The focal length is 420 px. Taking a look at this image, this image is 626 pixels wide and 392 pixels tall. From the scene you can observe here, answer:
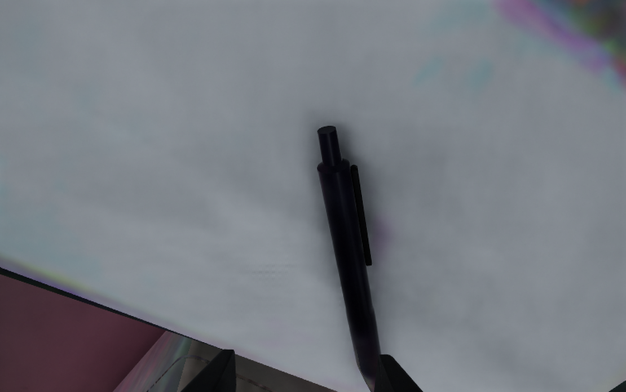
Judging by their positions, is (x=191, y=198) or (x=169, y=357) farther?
(x=169, y=357)

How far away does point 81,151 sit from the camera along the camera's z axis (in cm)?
12.5

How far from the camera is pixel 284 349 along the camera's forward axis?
172 millimetres

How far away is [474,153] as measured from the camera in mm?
125

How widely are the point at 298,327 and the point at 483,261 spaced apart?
0.073 m

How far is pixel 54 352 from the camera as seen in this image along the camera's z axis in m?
0.268

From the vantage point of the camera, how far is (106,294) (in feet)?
0.510

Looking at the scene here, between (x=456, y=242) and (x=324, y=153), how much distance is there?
59mm

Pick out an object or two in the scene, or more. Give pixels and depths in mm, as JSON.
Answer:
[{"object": "black pen", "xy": [358, 297], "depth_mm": 143}]

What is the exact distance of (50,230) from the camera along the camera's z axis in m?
0.140

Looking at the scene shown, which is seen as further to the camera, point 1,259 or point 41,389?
point 41,389

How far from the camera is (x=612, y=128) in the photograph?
4.78 inches

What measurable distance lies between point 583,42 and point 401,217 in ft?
0.223

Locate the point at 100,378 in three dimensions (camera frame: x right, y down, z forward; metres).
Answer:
(-0.141, 0.121, 0.282)

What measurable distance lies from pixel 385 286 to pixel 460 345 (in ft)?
0.154

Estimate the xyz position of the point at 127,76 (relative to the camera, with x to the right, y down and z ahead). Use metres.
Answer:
(-0.049, -0.032, 0.113)

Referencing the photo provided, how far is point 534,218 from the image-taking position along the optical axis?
0.138 metres

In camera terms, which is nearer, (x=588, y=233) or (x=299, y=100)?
(x=299, y=100)
